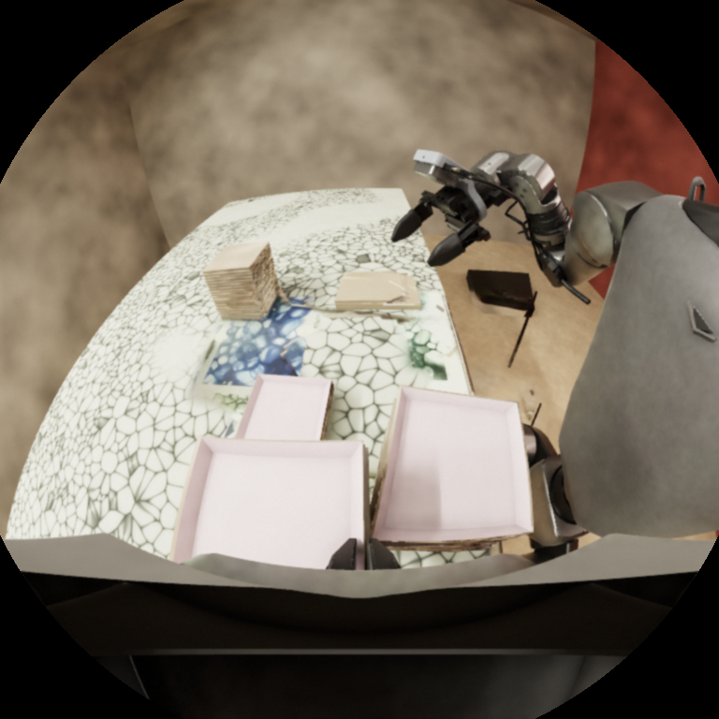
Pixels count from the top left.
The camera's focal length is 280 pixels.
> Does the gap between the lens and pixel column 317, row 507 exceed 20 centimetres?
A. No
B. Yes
A. No
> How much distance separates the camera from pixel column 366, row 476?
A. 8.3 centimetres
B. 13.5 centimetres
B. 13.5 centimetres
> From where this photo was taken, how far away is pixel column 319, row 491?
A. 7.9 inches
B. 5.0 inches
B. 5.0 inches
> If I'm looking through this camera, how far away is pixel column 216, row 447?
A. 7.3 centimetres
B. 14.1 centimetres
B. 14.1 centimetres
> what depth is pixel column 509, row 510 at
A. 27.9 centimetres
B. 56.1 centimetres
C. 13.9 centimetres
C. 13.9 centimetres
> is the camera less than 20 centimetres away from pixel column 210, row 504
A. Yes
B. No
A. Yes
